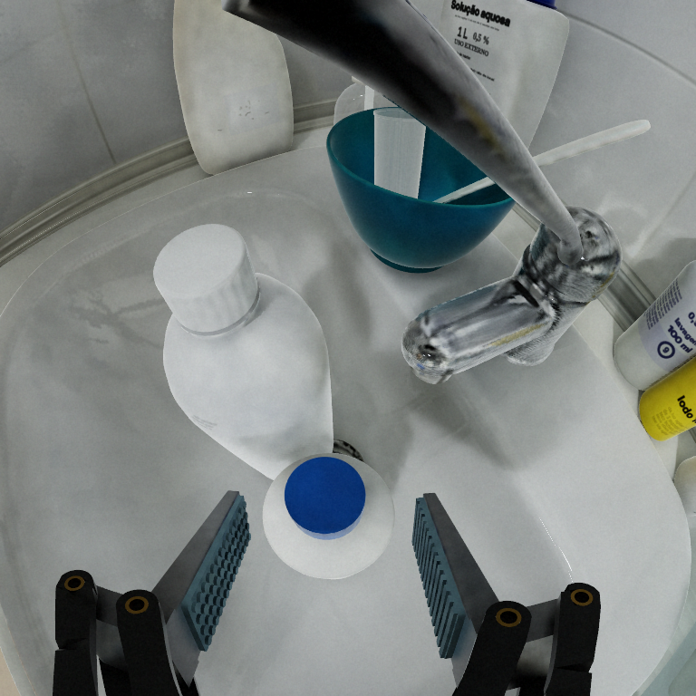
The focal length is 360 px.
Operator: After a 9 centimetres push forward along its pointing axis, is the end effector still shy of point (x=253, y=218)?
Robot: yes
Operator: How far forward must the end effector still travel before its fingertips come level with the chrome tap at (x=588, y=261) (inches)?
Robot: Ignoring sideways offset, the chrome tap at (x=588, y=261) is ahead of the fingertips along the gripper's pointing direction by 0.6 inches.
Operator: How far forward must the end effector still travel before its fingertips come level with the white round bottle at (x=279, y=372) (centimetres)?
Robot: The axial distance from the jaws to the white round bottle at (x=279, y=372) is 1.1 centimetres.
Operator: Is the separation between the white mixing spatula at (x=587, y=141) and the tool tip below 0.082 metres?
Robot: no
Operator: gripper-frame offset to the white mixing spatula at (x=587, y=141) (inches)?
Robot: In the gripper frame, the offset from the fingertips to the white mixing spatula at (x=587, y=141) is 4.5 inches right, 6.3 inches up and 0.3 inches forward.
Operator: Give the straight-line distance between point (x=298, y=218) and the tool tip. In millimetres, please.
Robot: Straight-line range from the fingertips to point (x=298, y=218): 256 millimetres.
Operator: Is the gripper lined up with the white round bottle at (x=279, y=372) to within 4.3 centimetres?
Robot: no
